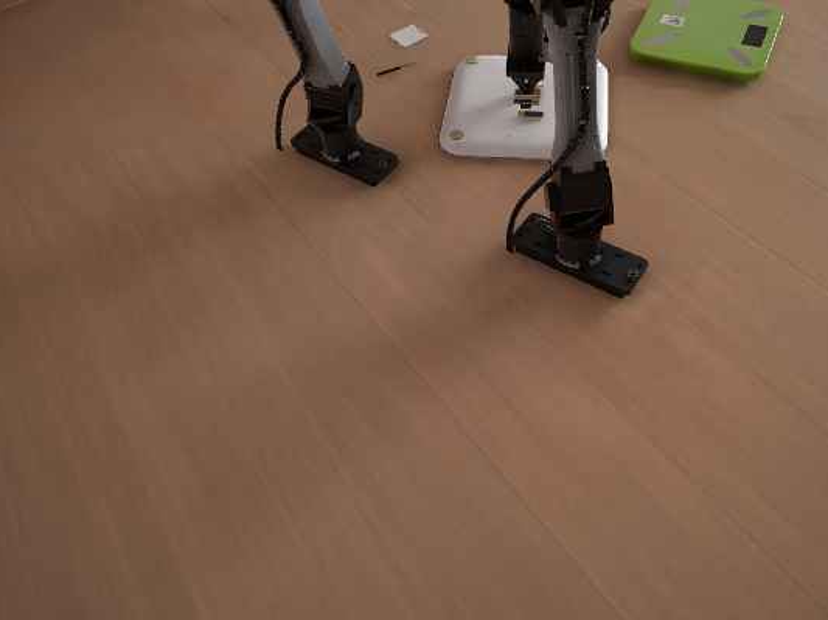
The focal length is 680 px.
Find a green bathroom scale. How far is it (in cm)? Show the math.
Position in the image: (688, 39)
Endpoints: (643, 20), (773, 46)
Size in pixels = sqrt((773 - 643)^2 + (46 - 20)^2) = 133 px
True size: about 25.2 cm
Distance = focal length * true size / size in pixels = 680 * 25.2 / 133 = 128.8 cm
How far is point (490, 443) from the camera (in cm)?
85.9
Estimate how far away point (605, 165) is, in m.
0.898
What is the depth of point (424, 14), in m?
1.477
